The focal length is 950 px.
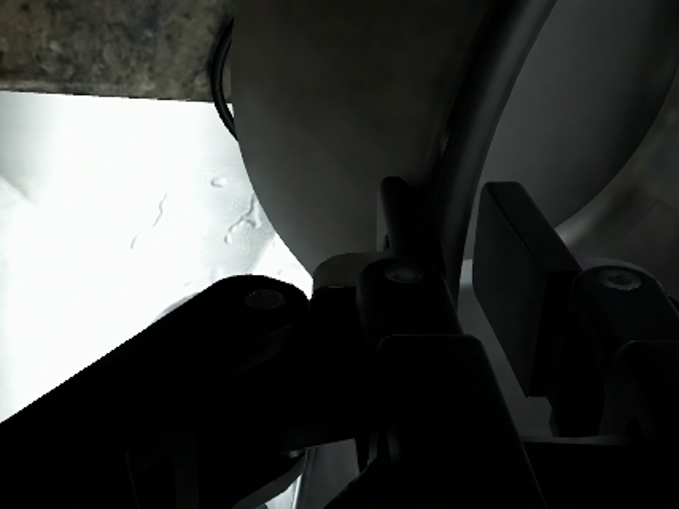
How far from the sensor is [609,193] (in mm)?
339

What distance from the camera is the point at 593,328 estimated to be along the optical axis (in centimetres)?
12.0

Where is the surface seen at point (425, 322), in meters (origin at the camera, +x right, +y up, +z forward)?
(0.010, -0.008, 0.116)

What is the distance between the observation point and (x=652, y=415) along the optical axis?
98 mm

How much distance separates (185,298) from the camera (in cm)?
77.6

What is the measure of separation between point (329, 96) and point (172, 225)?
0.56 meters

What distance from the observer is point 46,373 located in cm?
75.3

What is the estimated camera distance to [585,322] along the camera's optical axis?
12.3 centimetres

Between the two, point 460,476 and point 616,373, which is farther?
point 616,373

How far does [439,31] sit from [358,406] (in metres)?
0.07

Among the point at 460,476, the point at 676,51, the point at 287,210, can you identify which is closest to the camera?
the point at 460,476

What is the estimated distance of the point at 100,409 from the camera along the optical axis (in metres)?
0.10

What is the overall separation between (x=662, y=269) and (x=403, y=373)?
0.24 metres

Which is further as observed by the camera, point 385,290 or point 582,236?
point 582,236

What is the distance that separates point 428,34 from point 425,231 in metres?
0.04

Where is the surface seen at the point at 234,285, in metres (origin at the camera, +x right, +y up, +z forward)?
(-0.014, -0.004, 0.124)

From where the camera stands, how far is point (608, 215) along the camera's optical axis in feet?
1.12
